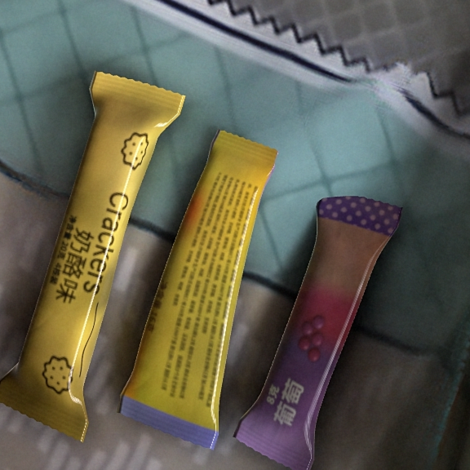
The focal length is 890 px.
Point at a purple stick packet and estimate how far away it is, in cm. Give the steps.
Position in the image: (289, 395)
Edges: (269, 458), (363, 196)
Apparent span = √((363 - 269)² + (458 - 196)²) = 278 px
Real span ≈ 9.8 cm
Distance = focal length · real span / apparent span = 890 · 9.8 / 278 = 31.4 cm
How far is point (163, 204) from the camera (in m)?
0.316
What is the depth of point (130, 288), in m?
0.318
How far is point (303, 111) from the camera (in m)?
0.318
